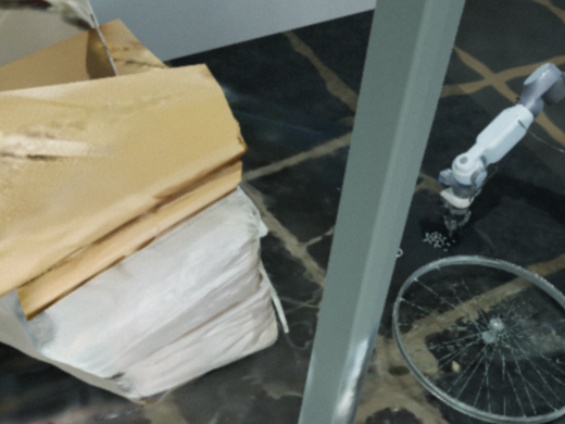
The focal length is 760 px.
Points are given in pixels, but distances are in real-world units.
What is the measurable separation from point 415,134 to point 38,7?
164.9cm

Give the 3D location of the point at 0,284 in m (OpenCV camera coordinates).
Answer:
(-0.604, 0.154, 1.597)

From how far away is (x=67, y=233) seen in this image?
5.541 feet

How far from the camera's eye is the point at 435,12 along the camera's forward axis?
3.244 feet

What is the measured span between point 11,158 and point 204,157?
0.46 meters

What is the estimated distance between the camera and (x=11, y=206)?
1700 millimetres

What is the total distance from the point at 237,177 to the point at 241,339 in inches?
19.91

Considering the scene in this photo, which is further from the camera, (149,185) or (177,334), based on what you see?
(177,334)

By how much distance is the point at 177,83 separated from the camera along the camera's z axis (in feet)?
6.29

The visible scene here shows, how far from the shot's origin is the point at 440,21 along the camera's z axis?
3.288 ft

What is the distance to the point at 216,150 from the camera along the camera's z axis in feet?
6.16

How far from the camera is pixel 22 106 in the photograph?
73.40 inches

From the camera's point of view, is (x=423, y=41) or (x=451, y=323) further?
(x=451, y=323)

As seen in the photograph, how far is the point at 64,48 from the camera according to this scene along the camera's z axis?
2.22m

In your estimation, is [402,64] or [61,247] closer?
[402,64]

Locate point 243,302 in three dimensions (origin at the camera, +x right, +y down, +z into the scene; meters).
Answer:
(-0.108, 0.254, 2.115)

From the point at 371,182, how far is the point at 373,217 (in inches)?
2.31
